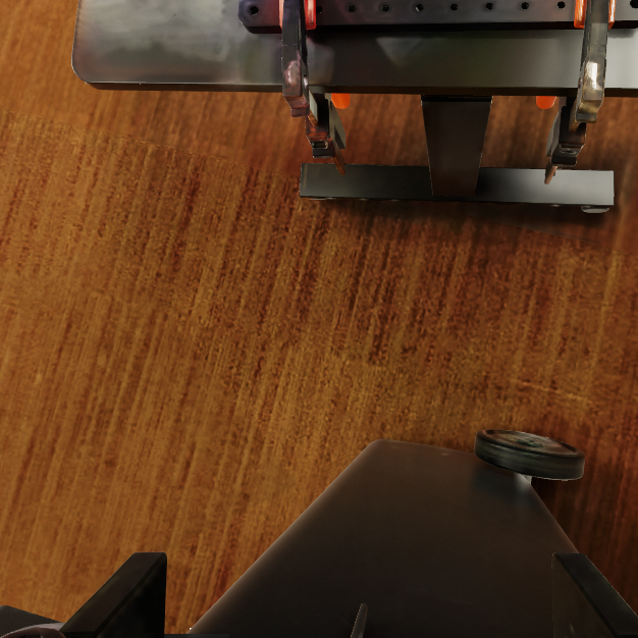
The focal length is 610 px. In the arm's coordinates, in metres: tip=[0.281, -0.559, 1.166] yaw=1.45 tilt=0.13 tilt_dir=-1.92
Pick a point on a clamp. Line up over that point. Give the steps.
Clamp: at (561, 140)
Where the gripper would land: (444, 357)
Offset right in the picture ≈ 0.108 m
Offset up in the picture ≈ 0.206 m
Picture right, in the arm's axes = (cos(yaw), sin(yaw)) = (cos(1.45), sin(1.45)) = (0.121, 0.993)
Picture up, in the arm's axes = (-sin(yaw), cos(yaw)) = (-0.993, 0.121)
Move = offset right × picture right + offset up × picture up = 0.108 × (0.121, 0.993) + 0.206 × (-0.993, 0.121) = (-0.191, 0.132) m
Target = tip + move = (0.281, -0.559) + (-0.191, 0.132) = (0.090, -0.427) m
Distance to move = √((-0.191)² + 0.132²) = 0.232 m
Lined up before the move (within 0.02 m)? 0.232 ≥ 0.02, so no
